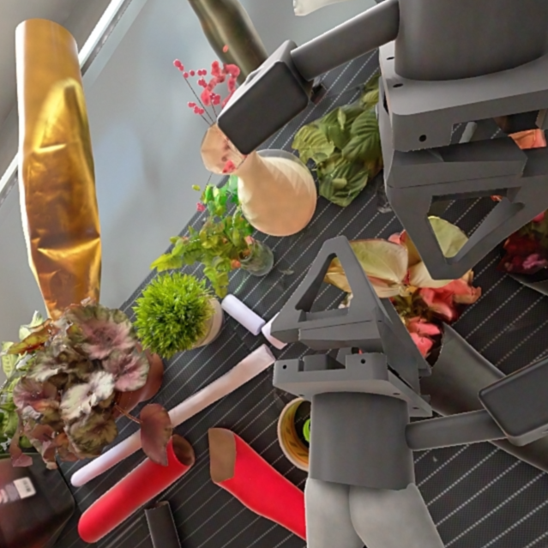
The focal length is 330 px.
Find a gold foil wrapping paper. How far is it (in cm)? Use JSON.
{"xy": [69, 158], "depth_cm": 61.8}
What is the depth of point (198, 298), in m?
0.442
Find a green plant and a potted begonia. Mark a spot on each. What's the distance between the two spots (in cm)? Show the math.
Green plant: pixel (201, 313), depth ≈ 44.6 cm
Potted begonia: pixel (87, 398), depth ≈ 39.0 cm
Gap in the image plane ≈ 15.8 cm
Depth gap = 44.6 - 39.0 = 5.6 cm
Total distance = sqrt(gap in the image plane^2 + depth gap^2) = sqrt(15.8^2 + 5.6^2) = 16.8 cm
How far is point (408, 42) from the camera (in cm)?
12.9
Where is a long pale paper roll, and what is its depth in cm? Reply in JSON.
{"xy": [201, 401], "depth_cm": 49.7}
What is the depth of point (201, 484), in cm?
50.7
